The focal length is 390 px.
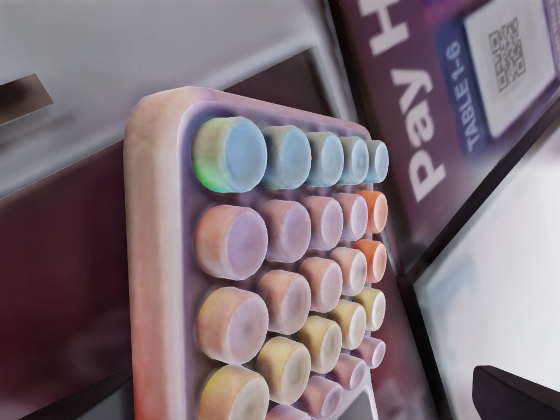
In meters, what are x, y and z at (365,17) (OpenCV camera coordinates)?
(0.038, -0.085, 0.171)

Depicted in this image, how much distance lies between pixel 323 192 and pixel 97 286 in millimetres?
76

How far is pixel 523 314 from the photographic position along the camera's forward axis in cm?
28.7

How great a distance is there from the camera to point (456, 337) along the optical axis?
22.8cm

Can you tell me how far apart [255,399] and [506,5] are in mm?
283

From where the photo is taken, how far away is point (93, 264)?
114 millimetres

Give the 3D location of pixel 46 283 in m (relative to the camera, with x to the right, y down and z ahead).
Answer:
(-0.064, 0.020, 0.107)

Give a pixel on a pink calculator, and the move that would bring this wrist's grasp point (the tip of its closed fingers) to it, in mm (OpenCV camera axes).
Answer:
(208, 219), offset (-23, -45, -19)

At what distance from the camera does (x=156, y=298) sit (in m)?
0.081

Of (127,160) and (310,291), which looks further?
(310,291)

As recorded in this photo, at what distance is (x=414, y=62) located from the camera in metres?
0.195

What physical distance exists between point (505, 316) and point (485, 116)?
0.138m

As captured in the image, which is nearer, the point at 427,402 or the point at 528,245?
the point at 427,402

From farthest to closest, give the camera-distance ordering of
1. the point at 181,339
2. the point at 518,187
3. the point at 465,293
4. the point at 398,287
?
the point at 518,187 → the point at 465,293 → the point at 398,287 → the point at 181,339

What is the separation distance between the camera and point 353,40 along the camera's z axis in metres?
0.168

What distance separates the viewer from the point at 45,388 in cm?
10.8

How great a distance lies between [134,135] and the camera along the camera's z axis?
0.266 ft

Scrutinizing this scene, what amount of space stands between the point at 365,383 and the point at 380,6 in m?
0.168
